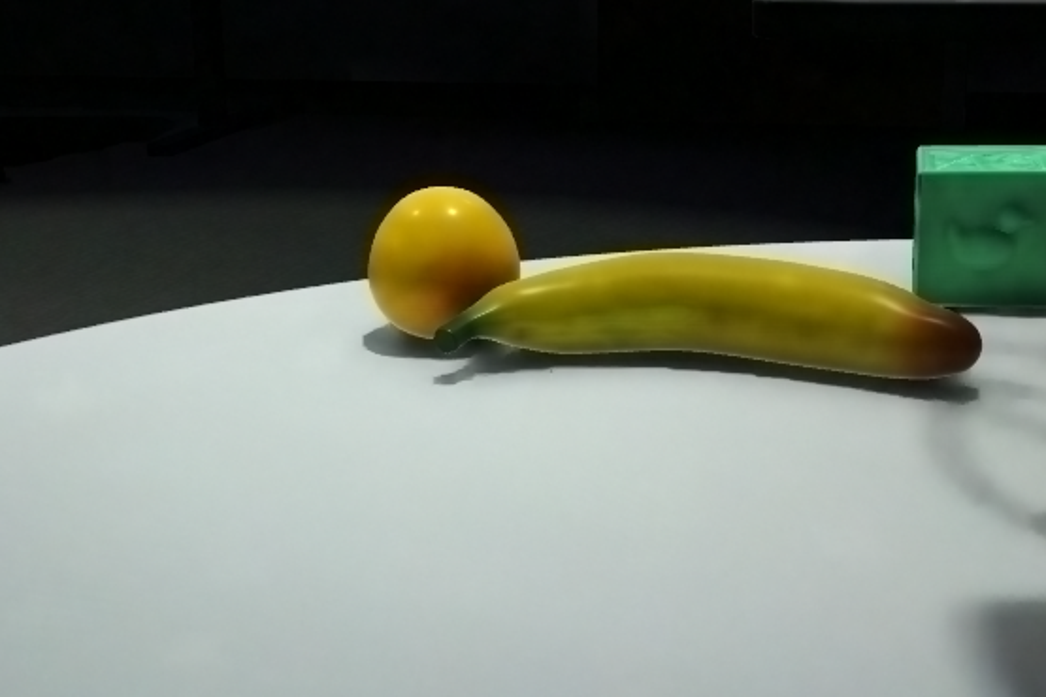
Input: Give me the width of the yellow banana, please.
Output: 0.035 m
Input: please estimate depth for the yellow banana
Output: 0.694 m
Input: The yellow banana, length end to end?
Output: 0.170 m
